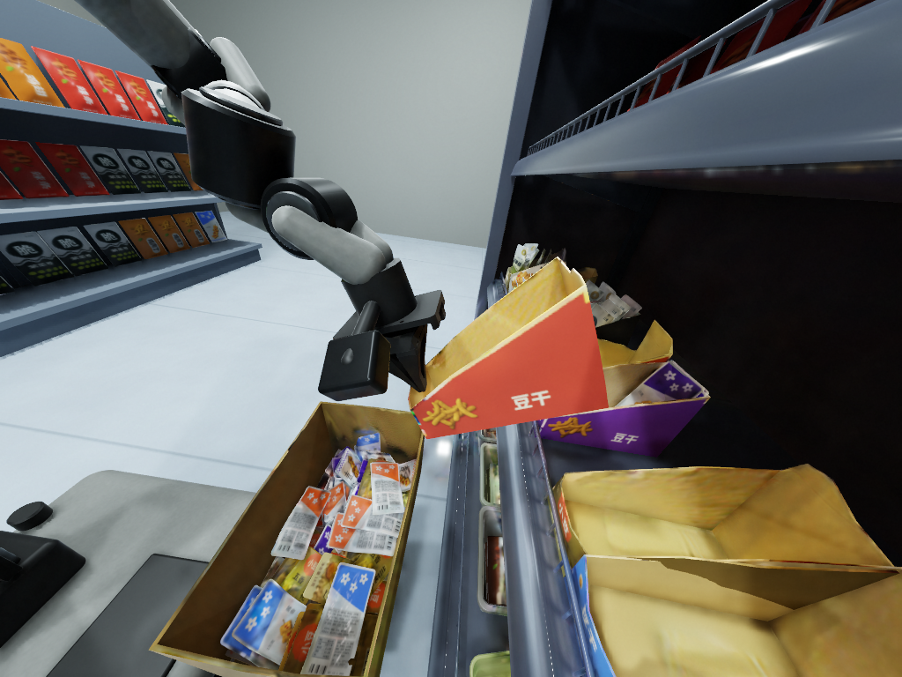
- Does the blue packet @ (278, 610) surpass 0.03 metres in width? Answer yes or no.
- Yes
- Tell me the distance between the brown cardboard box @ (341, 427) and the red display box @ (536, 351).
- Around 0.557 metres
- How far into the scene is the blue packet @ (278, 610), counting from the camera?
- Around 0.397 metres
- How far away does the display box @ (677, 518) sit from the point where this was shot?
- Around 0.295 metres
